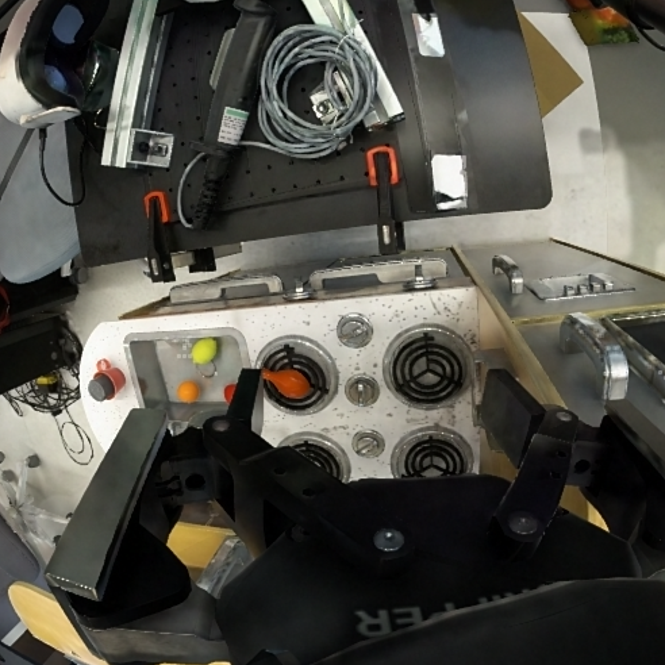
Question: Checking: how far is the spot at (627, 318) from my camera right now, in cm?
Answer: 33.5 cm

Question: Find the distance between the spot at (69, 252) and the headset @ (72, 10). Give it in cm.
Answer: 61.2 cm

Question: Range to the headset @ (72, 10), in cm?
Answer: 33.3 cm

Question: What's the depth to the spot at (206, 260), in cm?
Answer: 55.6 cm

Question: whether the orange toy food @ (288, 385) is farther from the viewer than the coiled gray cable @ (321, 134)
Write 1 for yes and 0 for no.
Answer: 1

